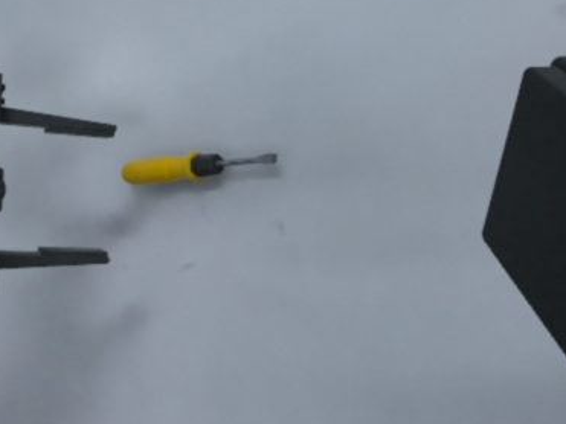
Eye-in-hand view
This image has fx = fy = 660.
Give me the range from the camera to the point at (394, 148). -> 35.4 centimetres
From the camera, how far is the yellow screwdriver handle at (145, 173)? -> 45.0 centimetres
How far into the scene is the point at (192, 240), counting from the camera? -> 44.5 centimetres
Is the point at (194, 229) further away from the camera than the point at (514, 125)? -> yes
